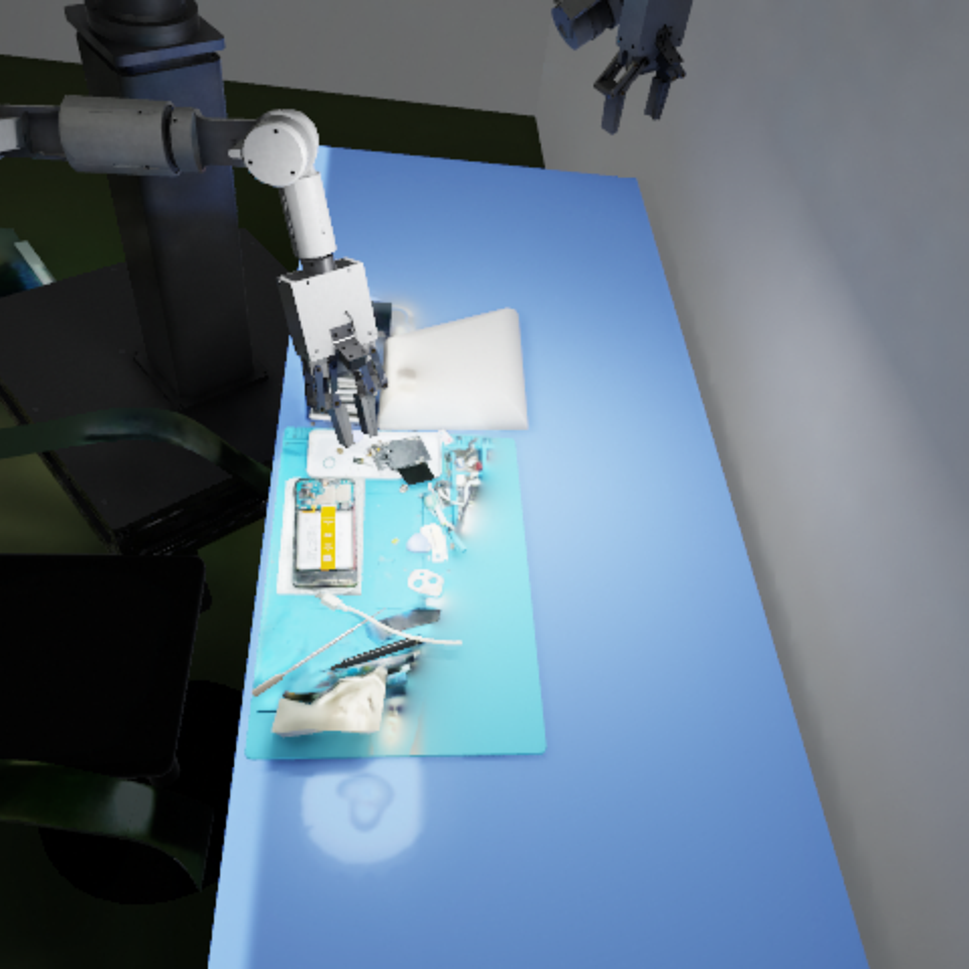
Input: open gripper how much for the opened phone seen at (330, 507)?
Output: Approx. 7.3 centimeters.
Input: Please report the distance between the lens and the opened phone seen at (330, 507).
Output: Approx. 108.4 centimeters.
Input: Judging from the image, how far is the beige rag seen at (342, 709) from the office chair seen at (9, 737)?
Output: Approx. 54.3 centimeters.
